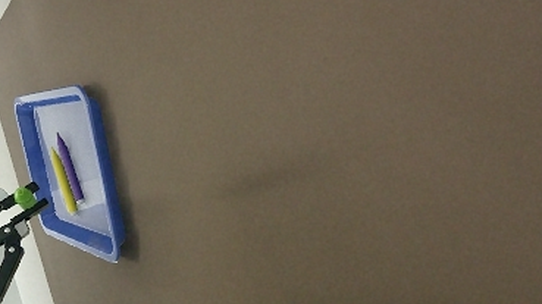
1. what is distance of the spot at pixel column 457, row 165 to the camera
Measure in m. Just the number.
0.380
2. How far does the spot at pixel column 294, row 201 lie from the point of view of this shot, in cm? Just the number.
49.4
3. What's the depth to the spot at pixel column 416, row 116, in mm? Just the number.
392
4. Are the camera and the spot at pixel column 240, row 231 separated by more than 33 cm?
yes
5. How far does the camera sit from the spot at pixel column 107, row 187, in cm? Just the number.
73.3
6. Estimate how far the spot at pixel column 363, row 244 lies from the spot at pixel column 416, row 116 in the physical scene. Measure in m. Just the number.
0.115
